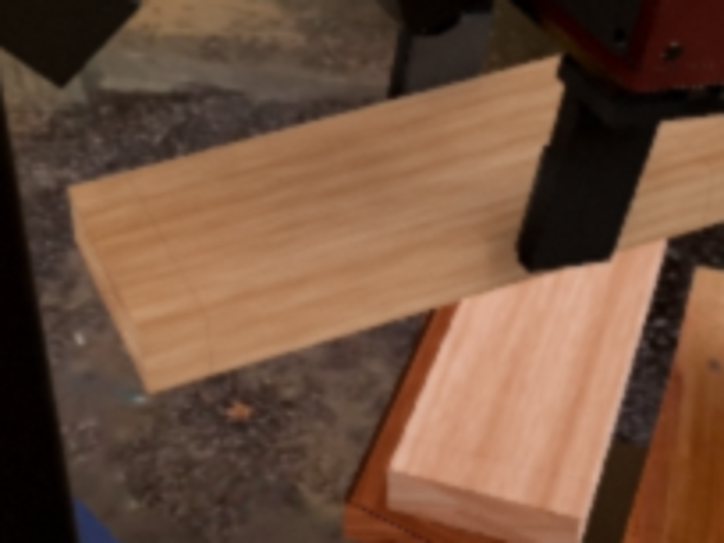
**Question:** How far does the point at column 658, row 5 lie from the point of view of this shot? Roughly is fine.
**Answer:** 36 cm

**Question:** Need the closer of the light wooden block near column 292, row 243 and the point at column 65, row 505 to the camera.
**Answer:** the light wooden block near column 292, row 243

**Question:** Compute the depth of the point at column 250, row 143 in camera coordinates. Roughly is fine.
**Answer:** 47 cm

**Question:** Range to the point at column 491, row 456? Roughly is fine.
**Answer:** 60 cm

**Question:** Give the depth of the point at column 108, row 228 relative to the camera. Roughly is fine.
**Answer:** 44 cm

